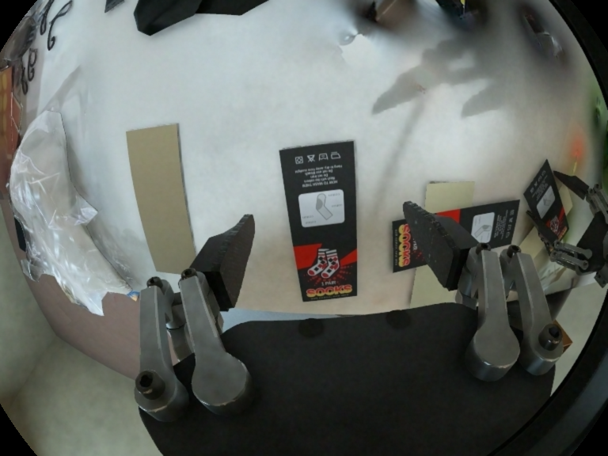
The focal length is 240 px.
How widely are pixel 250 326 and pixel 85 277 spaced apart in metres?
0.353

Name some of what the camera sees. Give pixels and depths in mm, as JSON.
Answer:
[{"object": "clear plastic bags", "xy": [33, 191], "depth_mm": 163}, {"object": "blank tag", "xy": [161, 177], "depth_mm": 213}, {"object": "rectangular card", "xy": [441, 194], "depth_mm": 218}]

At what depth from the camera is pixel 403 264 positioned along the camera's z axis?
0.832 ft

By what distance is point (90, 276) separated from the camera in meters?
0.240

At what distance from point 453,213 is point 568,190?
245 millimetres

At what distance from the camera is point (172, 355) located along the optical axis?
4.105ft

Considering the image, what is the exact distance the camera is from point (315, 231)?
23.9 cm

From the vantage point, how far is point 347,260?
0.254 meters

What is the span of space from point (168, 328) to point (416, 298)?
28.5 centimetres

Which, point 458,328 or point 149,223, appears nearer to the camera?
point 458,328

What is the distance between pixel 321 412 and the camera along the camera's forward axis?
1.30 inches

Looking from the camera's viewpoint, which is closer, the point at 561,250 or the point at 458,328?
the point at 458,328

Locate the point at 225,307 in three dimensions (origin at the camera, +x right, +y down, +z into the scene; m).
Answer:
(-0.031, 0.031, 0.087)

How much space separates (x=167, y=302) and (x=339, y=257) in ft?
0.670

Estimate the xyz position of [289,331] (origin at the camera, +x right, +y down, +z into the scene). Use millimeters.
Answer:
(-3, 23, 51)

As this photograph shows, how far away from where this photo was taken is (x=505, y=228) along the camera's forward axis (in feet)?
0.753

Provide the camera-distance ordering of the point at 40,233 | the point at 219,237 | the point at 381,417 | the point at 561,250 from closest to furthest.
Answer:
the point at 381,417 → the point at 219,237 → the point at 561,250 → the point at 40,233

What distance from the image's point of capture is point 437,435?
0.082 ft
